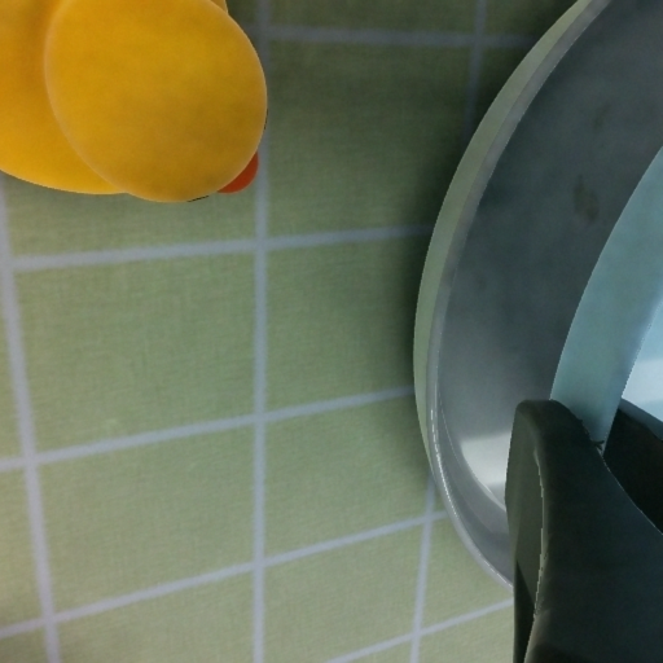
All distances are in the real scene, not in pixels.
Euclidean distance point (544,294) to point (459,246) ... 0.048 meters.
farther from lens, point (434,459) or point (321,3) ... Point (434,459).
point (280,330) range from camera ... 0.160 meters.
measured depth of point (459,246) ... 0.144 meters.
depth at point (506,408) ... 0.191 meters.
